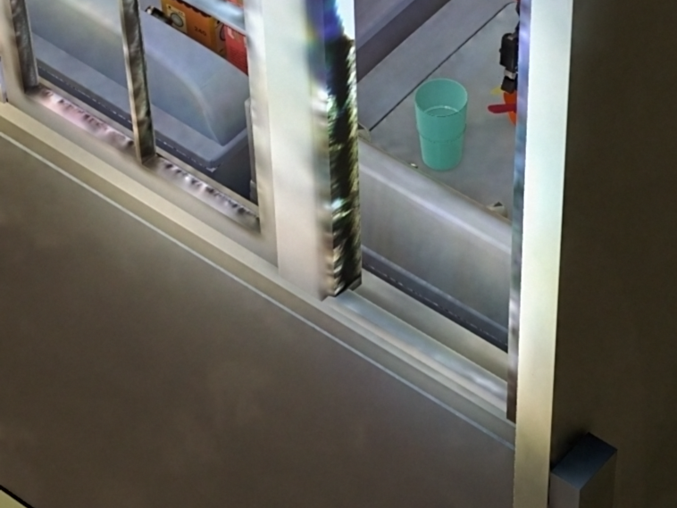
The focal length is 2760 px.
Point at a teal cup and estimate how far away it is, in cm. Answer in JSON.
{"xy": [446, 145], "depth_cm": 447.9}
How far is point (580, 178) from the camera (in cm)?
354.1
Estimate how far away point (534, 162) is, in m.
3.516
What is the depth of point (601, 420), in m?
4.009
